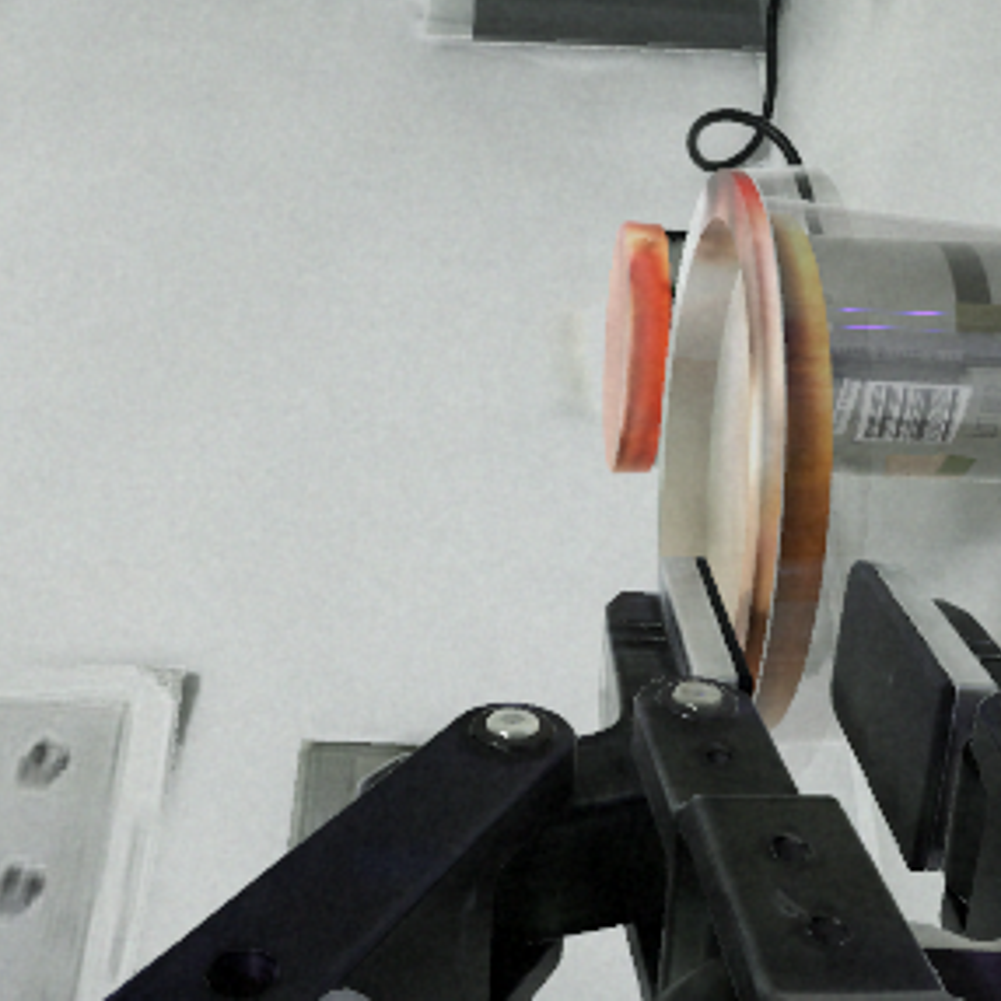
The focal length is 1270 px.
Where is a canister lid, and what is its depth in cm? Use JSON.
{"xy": [642, 288], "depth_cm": 35.3}
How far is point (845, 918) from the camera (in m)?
0.085
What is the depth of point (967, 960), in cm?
9.1
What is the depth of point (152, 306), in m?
0.705
